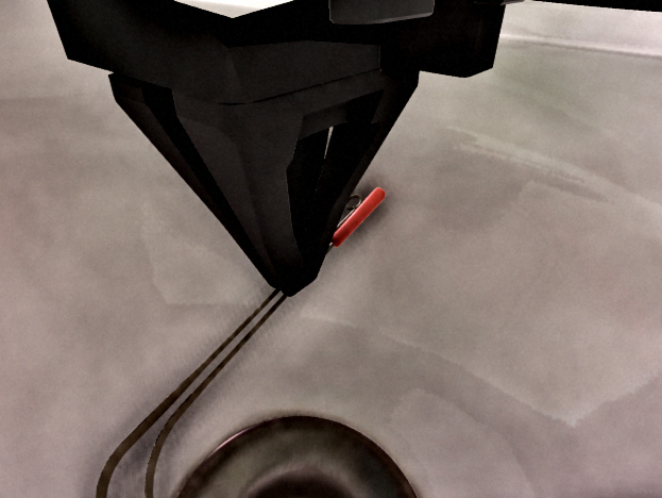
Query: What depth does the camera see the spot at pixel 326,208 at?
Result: 13.1 centimeters.
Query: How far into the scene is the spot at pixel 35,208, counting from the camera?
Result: 13.9 centimeters.
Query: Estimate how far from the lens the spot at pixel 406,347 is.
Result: 16.2 centimeters.
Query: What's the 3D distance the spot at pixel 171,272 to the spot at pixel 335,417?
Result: 8.4 centimeters.
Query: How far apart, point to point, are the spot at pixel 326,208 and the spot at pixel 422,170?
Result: 5.9 centimeters.
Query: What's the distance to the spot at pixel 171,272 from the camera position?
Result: 16.1 centimeters.
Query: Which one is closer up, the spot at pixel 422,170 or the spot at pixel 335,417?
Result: The spot at pixel 335,417.
